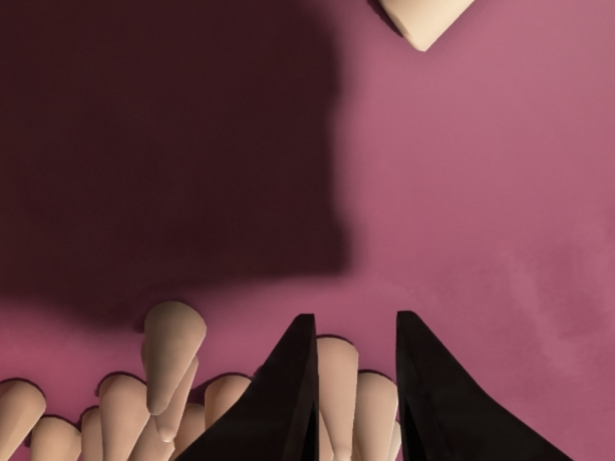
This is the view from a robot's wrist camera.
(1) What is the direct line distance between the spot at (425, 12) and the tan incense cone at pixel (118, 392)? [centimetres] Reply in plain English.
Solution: Close to 15.3 cm.
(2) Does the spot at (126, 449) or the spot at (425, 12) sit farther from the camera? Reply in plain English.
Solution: the spot at (126, 449)
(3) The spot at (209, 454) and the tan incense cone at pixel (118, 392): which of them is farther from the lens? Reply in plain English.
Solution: The tan incense cone at pixel (118, 392) sits farther back.
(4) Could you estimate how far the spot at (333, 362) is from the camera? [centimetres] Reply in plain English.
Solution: Around 19.9 cm.
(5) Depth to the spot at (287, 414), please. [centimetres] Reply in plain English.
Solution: It's roughly 7.5 cm from the lens.
